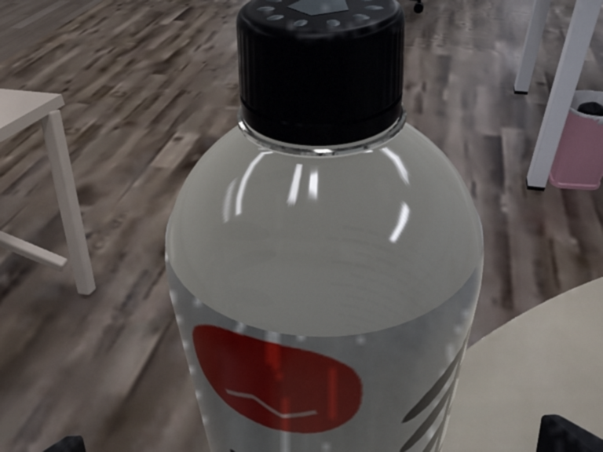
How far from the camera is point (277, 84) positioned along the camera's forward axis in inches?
3.57

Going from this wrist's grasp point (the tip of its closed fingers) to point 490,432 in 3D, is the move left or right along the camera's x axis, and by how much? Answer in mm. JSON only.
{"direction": "right", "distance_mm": 94}

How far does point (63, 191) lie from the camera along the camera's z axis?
49.20 inches

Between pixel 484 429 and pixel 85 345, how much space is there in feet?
3.774

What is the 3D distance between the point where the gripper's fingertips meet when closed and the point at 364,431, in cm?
1.3

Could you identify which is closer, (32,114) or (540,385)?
(540,385)

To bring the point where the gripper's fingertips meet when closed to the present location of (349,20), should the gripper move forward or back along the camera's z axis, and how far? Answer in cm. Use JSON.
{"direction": "back", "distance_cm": 1.9}

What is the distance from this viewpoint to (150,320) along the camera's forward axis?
1.304m

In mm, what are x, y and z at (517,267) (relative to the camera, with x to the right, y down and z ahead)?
(557, 109, 1409)

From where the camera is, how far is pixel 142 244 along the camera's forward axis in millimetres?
1523

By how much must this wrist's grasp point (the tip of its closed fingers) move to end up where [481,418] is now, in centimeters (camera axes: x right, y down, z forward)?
(9.1, 5.5, 17.4)

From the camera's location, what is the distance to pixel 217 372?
0.371 feet

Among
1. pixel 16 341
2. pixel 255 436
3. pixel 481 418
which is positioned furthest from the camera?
pixel 16 341

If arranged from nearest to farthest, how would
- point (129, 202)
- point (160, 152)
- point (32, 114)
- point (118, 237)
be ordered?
point (32, 114) → point (118, 237) → point (129, 202) → point (160, 152)

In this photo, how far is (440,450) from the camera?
151 millimetres

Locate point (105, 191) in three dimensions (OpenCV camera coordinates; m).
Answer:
(-0.621, -0.108, 1.727)

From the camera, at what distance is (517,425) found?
27.8 centimetres

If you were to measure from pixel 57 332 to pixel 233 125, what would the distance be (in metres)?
1.030

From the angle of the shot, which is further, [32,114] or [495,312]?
[495,312]

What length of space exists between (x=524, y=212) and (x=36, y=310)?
1.346 m

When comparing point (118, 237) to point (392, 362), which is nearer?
point (392, 362)

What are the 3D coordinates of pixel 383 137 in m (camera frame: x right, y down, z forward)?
(0.015, -0.016, 0.098)

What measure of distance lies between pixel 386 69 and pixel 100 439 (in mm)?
1150

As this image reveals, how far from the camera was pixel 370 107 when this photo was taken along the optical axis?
93 millimetres

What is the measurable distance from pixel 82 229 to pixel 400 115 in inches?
52.32

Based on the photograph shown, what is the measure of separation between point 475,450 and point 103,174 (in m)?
1.730

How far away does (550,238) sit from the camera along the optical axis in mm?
1493
